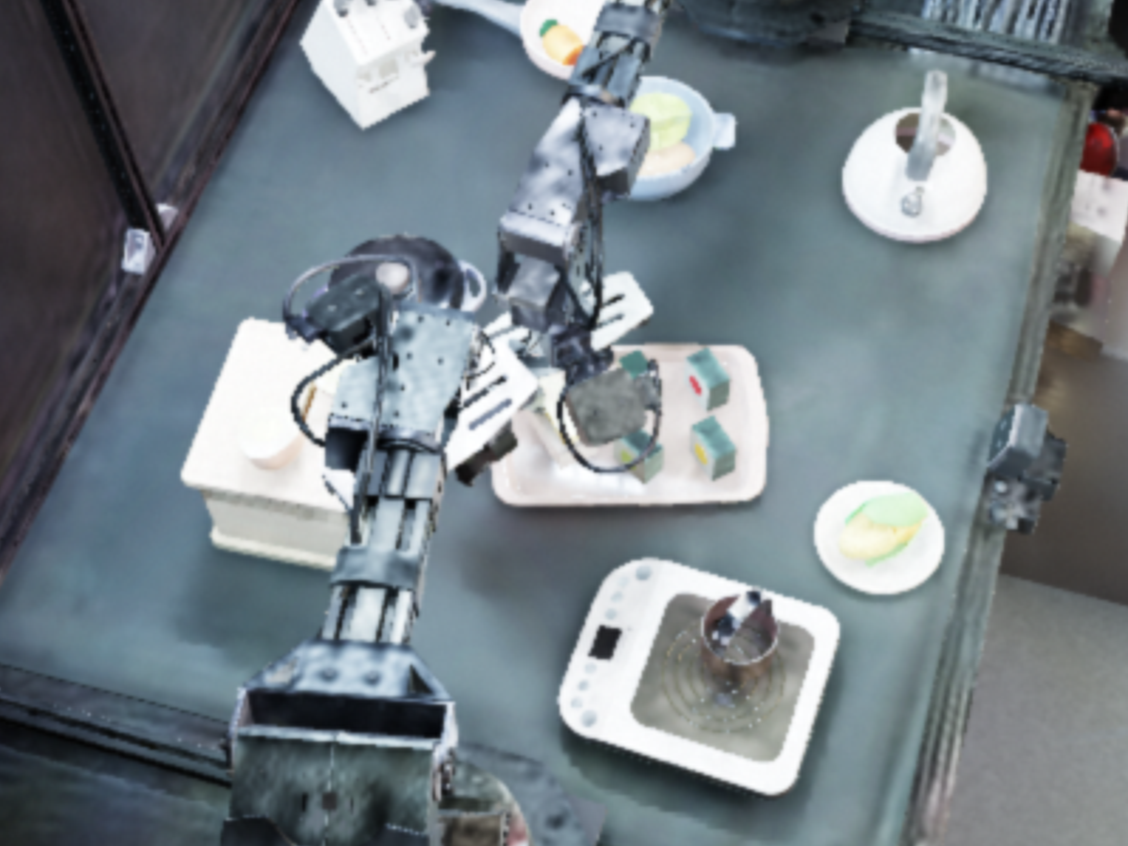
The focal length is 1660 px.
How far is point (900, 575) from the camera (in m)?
1.280
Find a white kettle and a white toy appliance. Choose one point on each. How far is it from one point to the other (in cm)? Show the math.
White kettle: pixel (914, 168), depth ≈ 137.7 cm
White toy appliance: pixel (640, 660), depth ≈ 122.3 cm
Difference in the image plane ≈ 46.1 cm
Depth difference = 137.7 − 122.3 = 15.4 cm
Distance = √(difference in the image plane² + depth difference²) = √(46.1² + 15.4²) = 48.6 cm
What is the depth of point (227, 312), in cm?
142.7
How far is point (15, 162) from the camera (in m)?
1.224
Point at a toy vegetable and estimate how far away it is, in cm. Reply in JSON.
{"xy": [866, 539], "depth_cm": 126.1}
